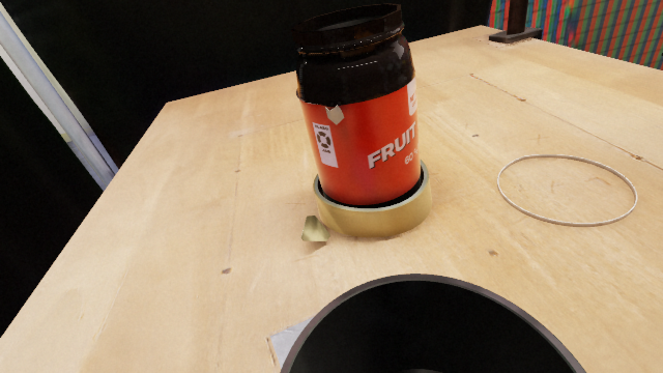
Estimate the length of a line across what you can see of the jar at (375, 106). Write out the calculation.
Physical span ≈ 6.7 cm
Endpoints: (302, 113), (417, 102)
Span in the image = √((417 − 302)² + (113 − 102)²) = 116 px
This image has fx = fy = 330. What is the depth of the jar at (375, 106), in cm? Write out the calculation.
Depth = focal length × physical span ÷ span in the image = 330 × 6.7 ÷ 116 = 19.1 cm
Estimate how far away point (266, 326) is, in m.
0.181
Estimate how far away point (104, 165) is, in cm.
65.0
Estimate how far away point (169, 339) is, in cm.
18.7
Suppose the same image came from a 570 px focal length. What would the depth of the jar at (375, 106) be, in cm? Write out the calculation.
Depth = focal length × physical span ÷ span in the image = 570 × 6.7 ÷ 116 = 32.9 cm
